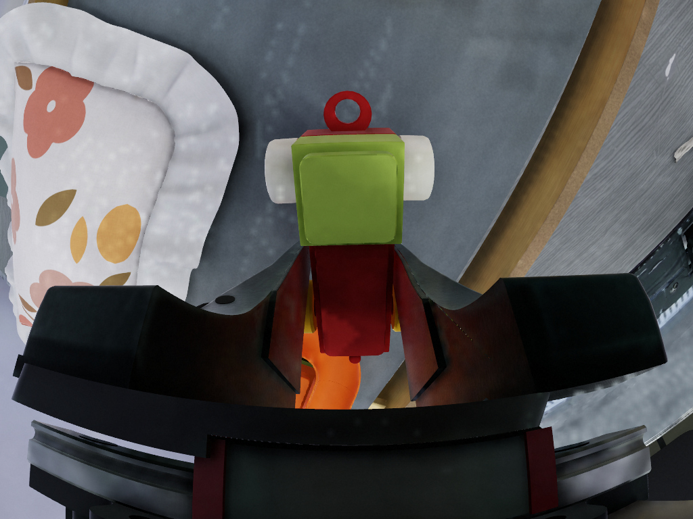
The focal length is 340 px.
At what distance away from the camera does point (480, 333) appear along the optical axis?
4.2 cm

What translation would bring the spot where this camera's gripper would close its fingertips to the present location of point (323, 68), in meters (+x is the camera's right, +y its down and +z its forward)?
(-0.014, -0.092, 0.017)

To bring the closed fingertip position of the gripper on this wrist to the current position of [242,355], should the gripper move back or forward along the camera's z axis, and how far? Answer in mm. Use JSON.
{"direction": "back", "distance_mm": 79}

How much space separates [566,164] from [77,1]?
0.33 meters

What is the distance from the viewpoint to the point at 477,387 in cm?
4.4

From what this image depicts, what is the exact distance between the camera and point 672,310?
28.2 cm

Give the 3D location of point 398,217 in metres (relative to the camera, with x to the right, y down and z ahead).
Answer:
(0.016, -0.012, 0.099)

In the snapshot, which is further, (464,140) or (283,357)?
(464,140)

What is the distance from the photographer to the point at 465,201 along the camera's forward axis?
0.18 metres

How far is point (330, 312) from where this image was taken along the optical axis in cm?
13.3

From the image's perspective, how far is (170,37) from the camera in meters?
0.15

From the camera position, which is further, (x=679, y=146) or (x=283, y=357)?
(x=679, y=146)

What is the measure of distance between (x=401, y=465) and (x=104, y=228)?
8.01 inches

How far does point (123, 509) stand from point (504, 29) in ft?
0.69

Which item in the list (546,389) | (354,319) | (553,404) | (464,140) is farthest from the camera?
(553,404)

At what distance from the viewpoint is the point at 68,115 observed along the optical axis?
0.427 ft

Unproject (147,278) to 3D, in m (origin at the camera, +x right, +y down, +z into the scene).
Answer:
(-0.138, 0.013, 0.204)

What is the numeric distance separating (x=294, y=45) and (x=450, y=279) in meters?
0.14

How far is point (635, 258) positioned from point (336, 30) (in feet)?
1.16

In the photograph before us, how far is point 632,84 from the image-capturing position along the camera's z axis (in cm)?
18.4

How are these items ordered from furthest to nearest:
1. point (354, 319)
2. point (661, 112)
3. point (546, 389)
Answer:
1. point (661, 112)
2. point (354, 319)
3. point (546, 389)

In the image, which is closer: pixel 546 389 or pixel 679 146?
pixel 546 389

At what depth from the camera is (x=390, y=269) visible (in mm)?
129

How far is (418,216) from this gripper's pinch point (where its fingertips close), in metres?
0.07

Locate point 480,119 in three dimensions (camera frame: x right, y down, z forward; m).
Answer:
(0.072, -0.076, 0.160)

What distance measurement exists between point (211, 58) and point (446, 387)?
7.63 inches

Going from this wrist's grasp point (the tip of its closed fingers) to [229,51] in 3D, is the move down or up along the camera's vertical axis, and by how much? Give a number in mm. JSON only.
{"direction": "up", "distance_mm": 107}
